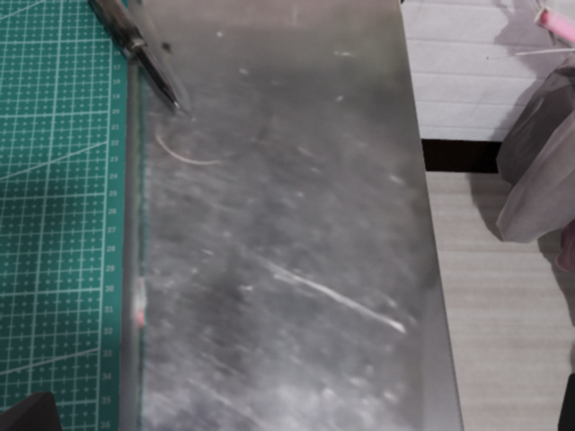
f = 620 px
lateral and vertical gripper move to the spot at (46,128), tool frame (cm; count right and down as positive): [-14, 3]
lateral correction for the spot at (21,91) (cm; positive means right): -15
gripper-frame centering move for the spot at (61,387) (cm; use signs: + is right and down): [-11, 11]
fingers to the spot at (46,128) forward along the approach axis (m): 0.24
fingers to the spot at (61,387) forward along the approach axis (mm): 131
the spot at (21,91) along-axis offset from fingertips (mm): 260
